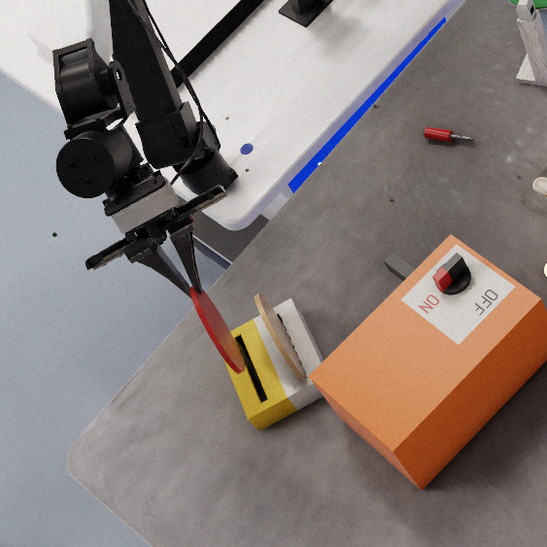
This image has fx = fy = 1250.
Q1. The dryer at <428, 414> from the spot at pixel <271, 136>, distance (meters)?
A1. 0.57 m

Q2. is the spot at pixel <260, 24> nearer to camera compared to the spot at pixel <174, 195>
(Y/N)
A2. N

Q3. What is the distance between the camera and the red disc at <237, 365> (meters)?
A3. 1.38 m

